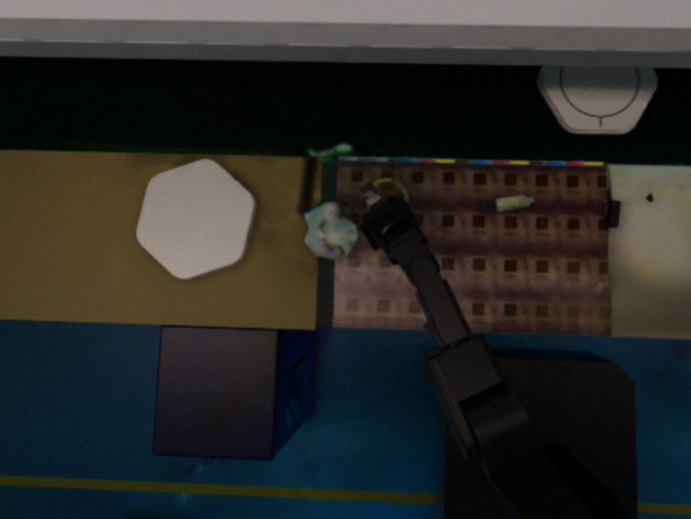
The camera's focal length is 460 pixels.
Prompt: Estimate the distance between the camera and the crumpled pale rag at pixel x=325, y=220. (in centimeters) Just the number.
Response: 94.9

Prompt: For this image, is pixel x=110, y=193 less than 50 centimeters away from the camera? True or false?
Response: False

Prompt: What's the range from the camera to pixel x=655, y=278, in centimeters? Just the number.
Response: 94.4

Prompt: Which object lies further away from the lens, pixel x=353, y=189 or pixel x=404, y=381?
Response: pixel x=404, y=381

Prompt: depth of pixel x=679, y=479
(in centimeters) Just the number.
Response: 169.2

Prompt: How far off is pixel x=404, y=67 from whoever took this picture, in centimeters? Just the number.
Response: 100.6

Prompt: What's the camera depth reading for pixel x=377, y=499, in centimeters? Just the number.
Response: 177.7

